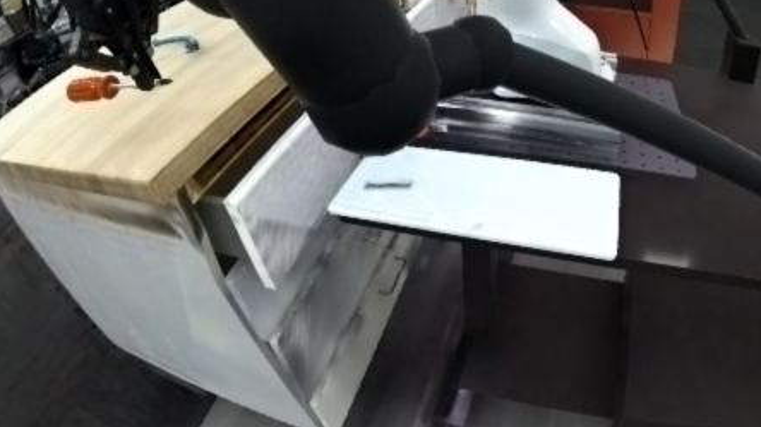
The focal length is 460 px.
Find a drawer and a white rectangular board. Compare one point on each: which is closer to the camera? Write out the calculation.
Drawer: at (347, 271), depth ~ 88.6 cm
White rectangular board: at (465, 180), depth ~ 55.6 cm
Compare the depths: 55.6 < 88.6
Closer: white rectangular board
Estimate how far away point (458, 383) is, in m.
1.01
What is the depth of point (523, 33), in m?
0.56
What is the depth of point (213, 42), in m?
0.78
